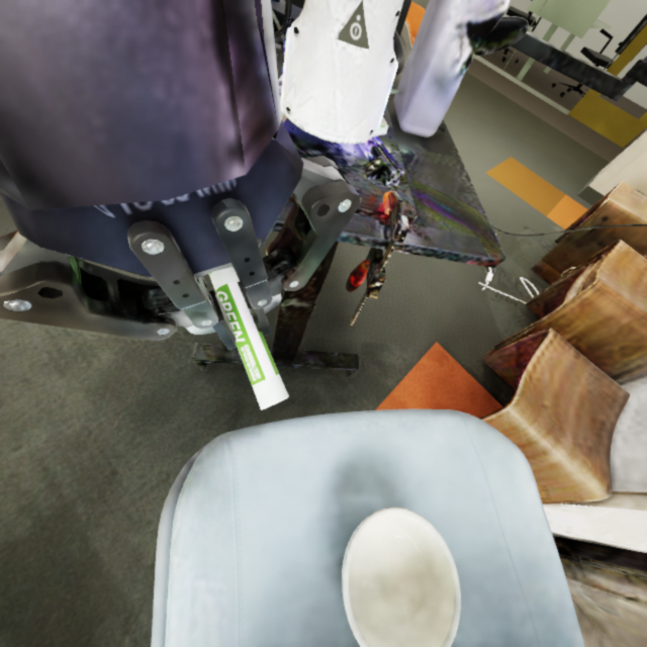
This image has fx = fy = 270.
How far back from the lens is the spot at pixel 591,540, in inches?
30.7 inches
Would you say the wooden stool at 587,403 sits under 20 inches away from the camera?
No
the depth at the white bowl at 382,586, in inches?
12.7 inches
Looking at this photo, what's the depth of the spot at pixel 3,315, in inches?
3.3 inches
The spot at pixel 264,436 vs the spot at pixel 158,643: how much deeper into the scene is the first, in inches?
5.5 inches
If I drew a straight line from the white bowl at 382,586 to the wooden stool at 587,403, how long would it be, in inches?
36.9 inches
If you measured from the camera, would the spot at pixel 369,188 or the spot at pixel 334,532 be closer?
The spot at pixel 334,532
